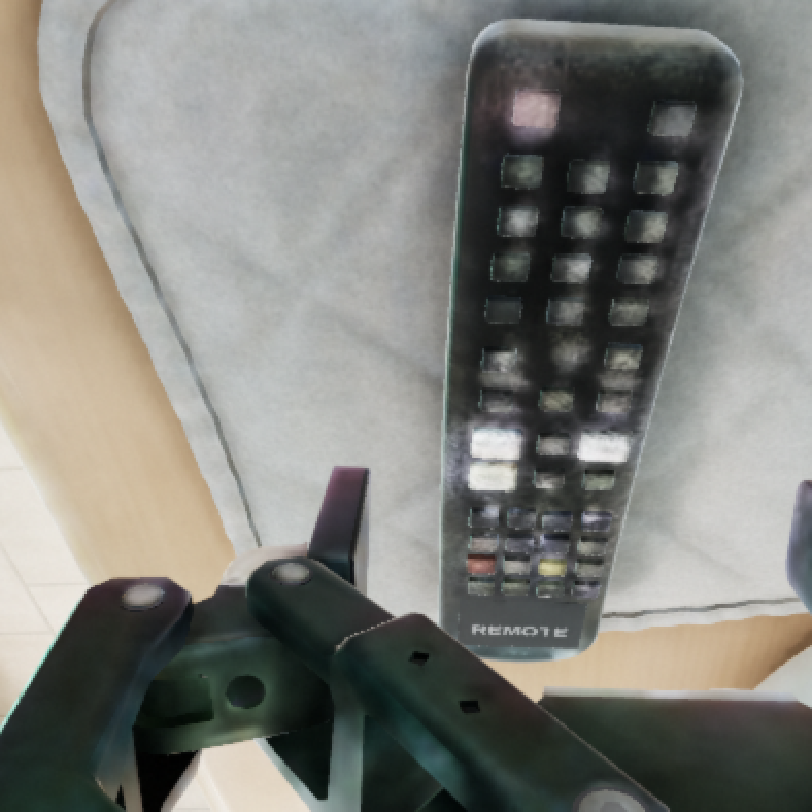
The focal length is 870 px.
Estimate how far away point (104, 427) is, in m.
0.226
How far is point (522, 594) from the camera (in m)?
0.221
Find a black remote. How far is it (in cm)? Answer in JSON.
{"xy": [557, 194], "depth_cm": 14.9}
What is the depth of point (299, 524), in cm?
23.5
